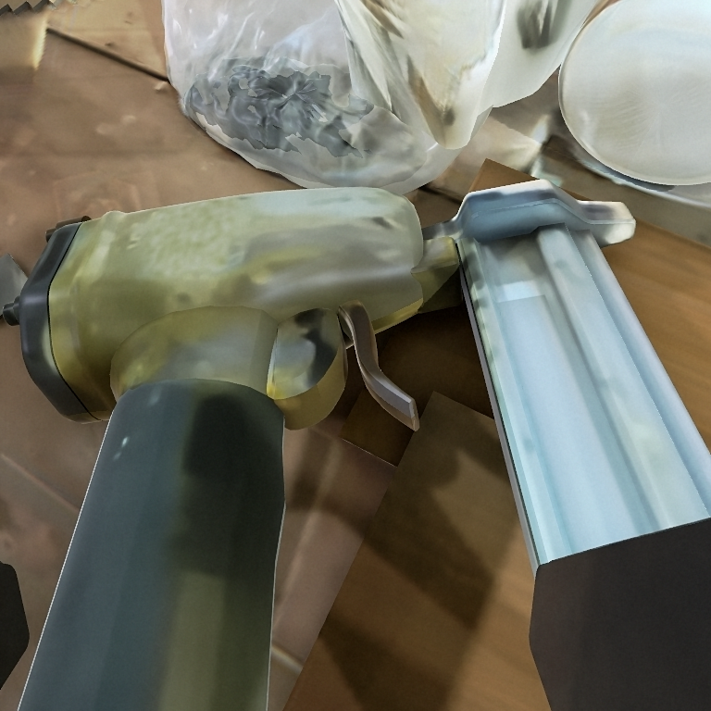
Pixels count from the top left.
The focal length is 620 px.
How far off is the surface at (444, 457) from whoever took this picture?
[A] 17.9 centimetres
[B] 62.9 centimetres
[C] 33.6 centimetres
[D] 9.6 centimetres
A
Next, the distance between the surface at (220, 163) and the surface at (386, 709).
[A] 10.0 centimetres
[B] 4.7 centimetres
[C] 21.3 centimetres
C
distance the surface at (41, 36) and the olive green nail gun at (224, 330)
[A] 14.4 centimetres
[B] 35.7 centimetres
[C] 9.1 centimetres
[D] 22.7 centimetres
D
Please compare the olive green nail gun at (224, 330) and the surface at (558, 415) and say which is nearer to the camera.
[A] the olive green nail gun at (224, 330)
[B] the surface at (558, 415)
B
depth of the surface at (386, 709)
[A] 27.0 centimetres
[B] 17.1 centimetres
B
